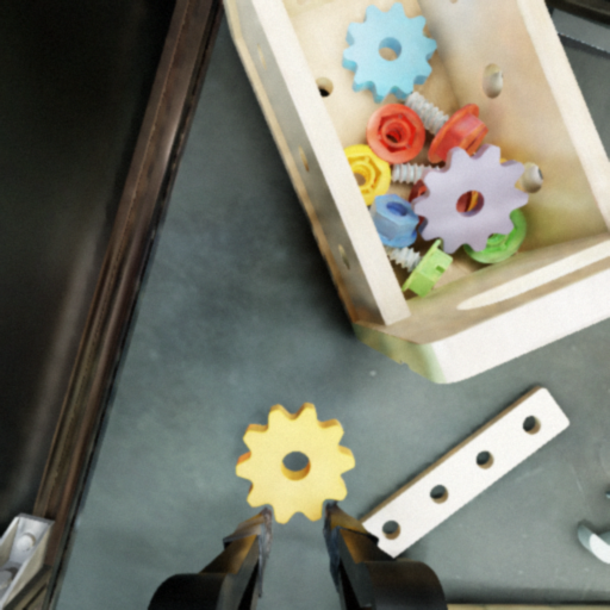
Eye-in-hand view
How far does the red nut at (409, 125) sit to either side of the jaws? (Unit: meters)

right: 0.063

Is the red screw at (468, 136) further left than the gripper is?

nope

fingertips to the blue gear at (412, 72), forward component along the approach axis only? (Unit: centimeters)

2.5

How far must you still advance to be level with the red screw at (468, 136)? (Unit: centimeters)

0.5

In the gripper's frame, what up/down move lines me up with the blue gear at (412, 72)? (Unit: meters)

up: 0.237

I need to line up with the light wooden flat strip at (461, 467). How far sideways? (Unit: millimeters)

right: 102

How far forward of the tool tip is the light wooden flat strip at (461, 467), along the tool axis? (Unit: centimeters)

5.0

